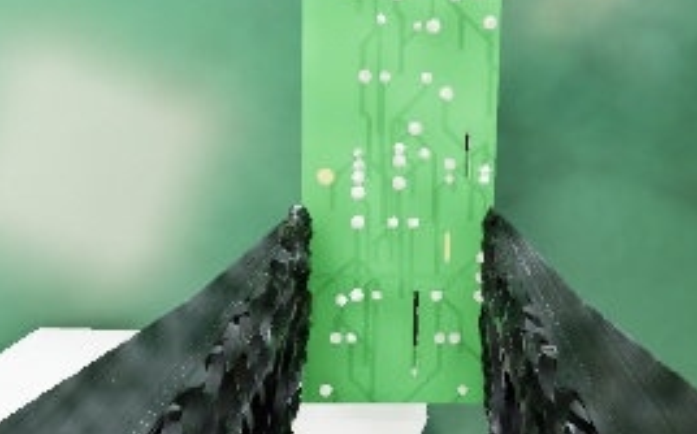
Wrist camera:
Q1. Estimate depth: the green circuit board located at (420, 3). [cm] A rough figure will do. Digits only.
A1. 8

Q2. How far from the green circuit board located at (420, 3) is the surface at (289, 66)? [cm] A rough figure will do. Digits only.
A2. 8

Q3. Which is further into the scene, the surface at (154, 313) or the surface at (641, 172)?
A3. surface at (154, 313)

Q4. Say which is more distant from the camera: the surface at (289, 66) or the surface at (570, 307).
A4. surface at (289, 66)

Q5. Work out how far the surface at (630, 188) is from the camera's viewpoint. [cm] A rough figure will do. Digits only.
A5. 15

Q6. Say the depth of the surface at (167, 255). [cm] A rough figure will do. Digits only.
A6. 18

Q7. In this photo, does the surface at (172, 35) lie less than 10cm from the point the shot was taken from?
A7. no

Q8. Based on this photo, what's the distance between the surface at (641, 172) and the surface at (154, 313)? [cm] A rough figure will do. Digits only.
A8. 17

